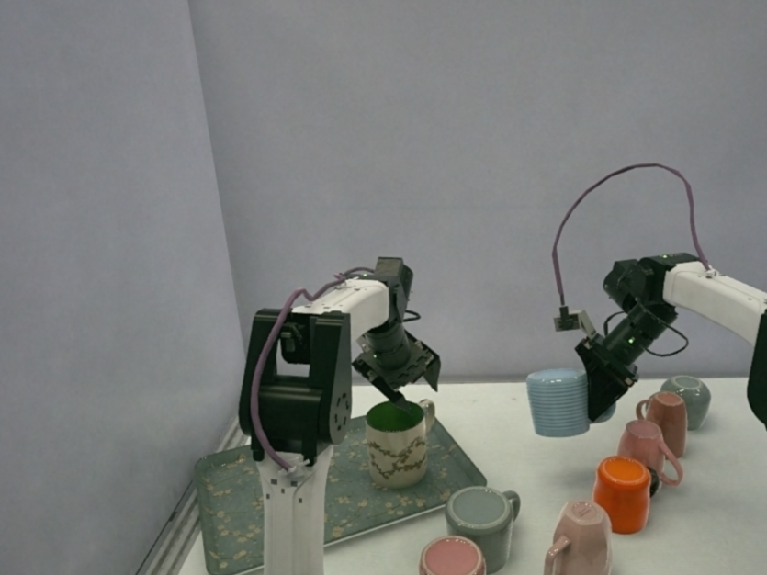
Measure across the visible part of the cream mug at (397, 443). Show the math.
True size ≈ 9.9 cm
Edge pixels: (367, 445), (426, 443)
Size in the image = √((426 - 367)² + (445 - 443)²) = 59 px
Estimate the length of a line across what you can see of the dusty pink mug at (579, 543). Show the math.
True size ≈ 8.0 cm
Edge pixels: (551, 543), (611, 543)
Size in the image = 611 - 551 = 60 px
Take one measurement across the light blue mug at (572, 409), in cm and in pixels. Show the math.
True size ≈ 11.4 cm
Edge pixels: (566, 368), (577, 435)
Size in the image = √((577 - 566)² + (435 - 368)²) = 68 px
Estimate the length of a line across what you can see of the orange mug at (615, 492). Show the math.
True size ≈ 8.6 cm
Edge pixels: (594, 485), (649, 504)
Size in the image = √((649 - 594)² + (504 - 485)²) = 58 px
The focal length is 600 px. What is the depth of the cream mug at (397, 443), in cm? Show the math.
Distance from the camera = focal length × true size / size in the image = 600 × 9.9 / 59 = 100.7 cm
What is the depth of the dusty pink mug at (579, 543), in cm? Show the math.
Distance from the camera = focal length × true size / size in the image = 600 × 8.0 / 60 = 80.0 cm
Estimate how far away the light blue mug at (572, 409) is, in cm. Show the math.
Distance from the camera = focal length × true size / size in the image = 600 × 11.4 / 68 = 100.6 cm
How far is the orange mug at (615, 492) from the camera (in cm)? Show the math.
Distance from the camera = focal length × true size / size in the image = 600 × 8.6 / 58 = 89.0 cm
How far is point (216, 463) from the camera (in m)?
1.09
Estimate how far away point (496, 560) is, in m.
0.85
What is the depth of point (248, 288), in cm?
130.4
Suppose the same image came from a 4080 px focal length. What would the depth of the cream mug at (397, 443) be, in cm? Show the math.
Distance from the camera = focal length × true size / size in the image = 4080 × 9.9 / 59 = 684.6 cm
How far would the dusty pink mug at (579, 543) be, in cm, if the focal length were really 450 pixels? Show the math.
Distance from the camera = focal length × true size / size in the image = 450 × 8.0 / 60 = 60.0 cm
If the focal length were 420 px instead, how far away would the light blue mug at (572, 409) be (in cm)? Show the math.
Distance from the camera = focal length × true size / size in the image = 420 × 11.4 / 68 = 70.4 cm
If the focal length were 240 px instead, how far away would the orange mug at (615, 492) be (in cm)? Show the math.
Distance from the camera = focal length × true size / size in the image = 240 × 8.6 / 58 = 35.6 cm
